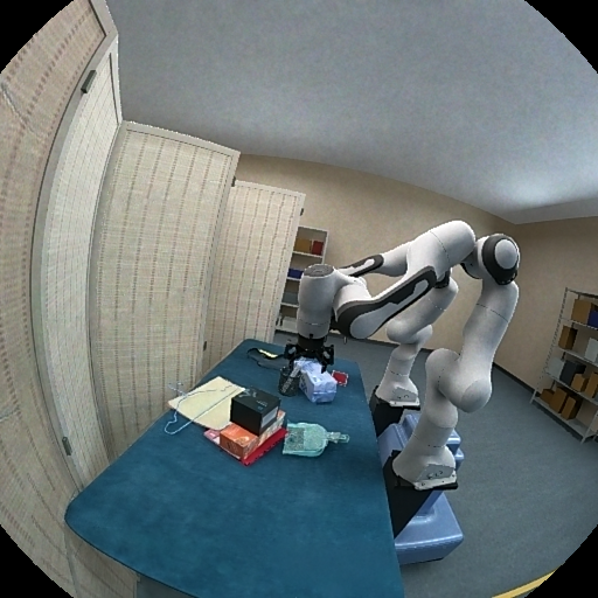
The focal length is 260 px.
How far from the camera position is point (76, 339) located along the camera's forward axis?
0.543 metres

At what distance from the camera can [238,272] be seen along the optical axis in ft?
4.947

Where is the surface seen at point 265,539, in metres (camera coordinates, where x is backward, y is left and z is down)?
(-0.374, 0.070, 0.506)

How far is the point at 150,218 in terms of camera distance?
774 millimetres

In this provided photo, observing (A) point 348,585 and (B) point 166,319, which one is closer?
(A) point 348,585

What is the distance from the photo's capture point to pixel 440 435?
549 mm

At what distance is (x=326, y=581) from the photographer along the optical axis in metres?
0.280

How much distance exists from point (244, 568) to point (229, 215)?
5.066ft

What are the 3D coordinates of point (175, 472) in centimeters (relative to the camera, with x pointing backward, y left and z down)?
(-49.9, 31.2, 44.0)

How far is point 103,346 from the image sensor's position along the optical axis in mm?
754

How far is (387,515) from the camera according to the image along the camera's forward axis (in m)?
0.462

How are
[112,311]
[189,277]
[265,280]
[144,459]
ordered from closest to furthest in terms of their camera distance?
[144,459] < [112,311] < [189,277] < [265,280]

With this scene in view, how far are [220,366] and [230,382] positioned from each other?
0.577 ft

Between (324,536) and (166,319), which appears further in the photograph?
(166,319)

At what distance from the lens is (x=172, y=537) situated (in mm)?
314

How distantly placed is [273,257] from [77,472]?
1.406 m

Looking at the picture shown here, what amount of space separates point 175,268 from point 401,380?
1.045 metres
